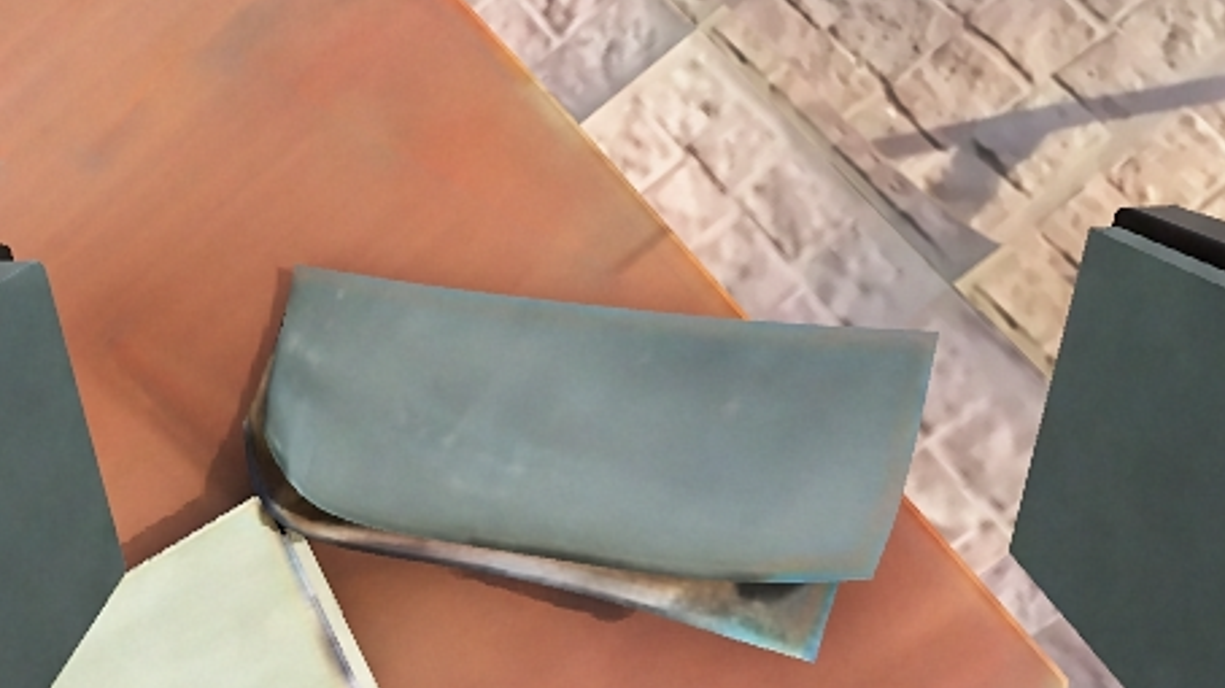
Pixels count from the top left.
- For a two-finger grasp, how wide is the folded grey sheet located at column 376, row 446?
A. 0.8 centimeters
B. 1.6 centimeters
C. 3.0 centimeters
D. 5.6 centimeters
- D
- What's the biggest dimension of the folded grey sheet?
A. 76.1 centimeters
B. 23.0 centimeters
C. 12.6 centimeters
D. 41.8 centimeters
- C
